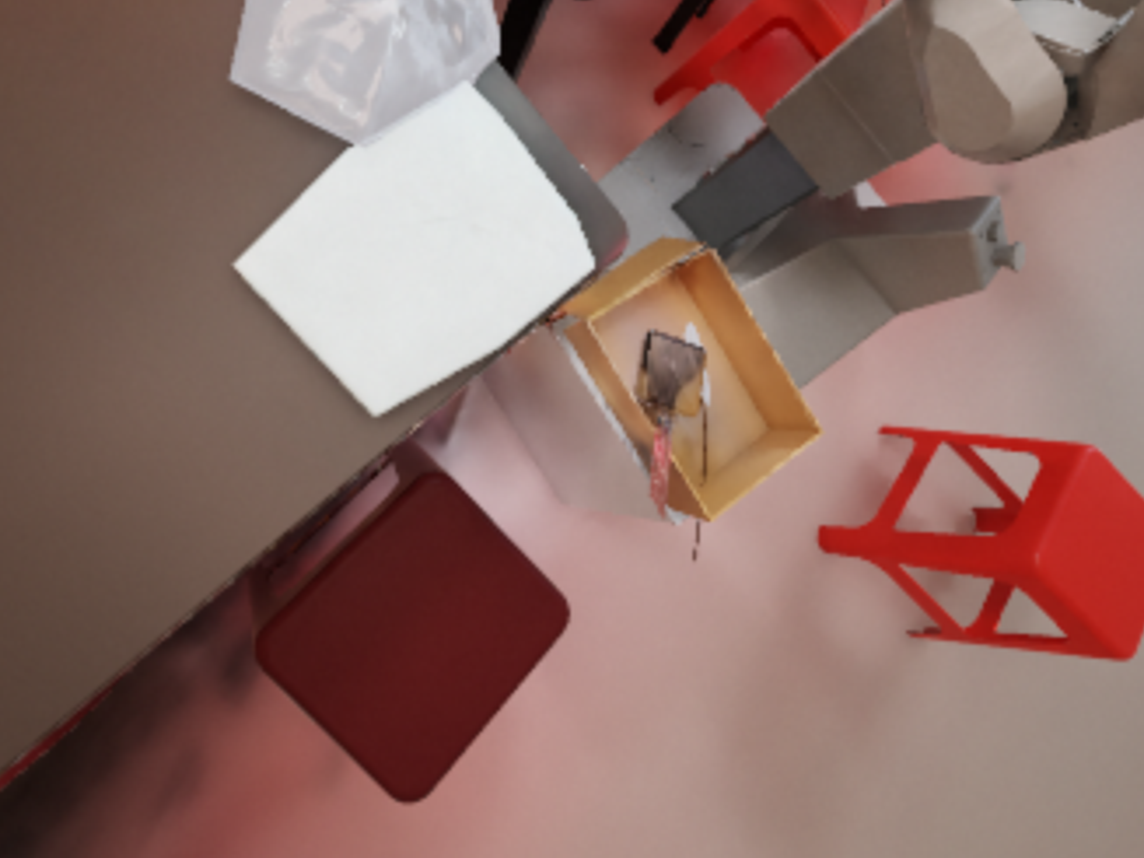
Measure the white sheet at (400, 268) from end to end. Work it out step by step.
True span ~ 24.2 cm
Edges: (308, 344), (531, 160)
Apparent span = sqrt((531 - 308)**2 + (344 - 160)**2) = 289 px
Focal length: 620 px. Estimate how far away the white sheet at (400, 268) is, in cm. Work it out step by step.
Depth = focal length * true span / apparent span = 620 * 24.2 / 289 = 51.9 cm
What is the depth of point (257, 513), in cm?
44.2
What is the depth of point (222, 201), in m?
0.472
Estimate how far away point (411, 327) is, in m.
0.486
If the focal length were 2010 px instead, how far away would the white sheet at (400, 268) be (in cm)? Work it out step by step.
Depth = focal length * true span / apparent span = 2010 * 24.2 / 289 = 168.3 cm
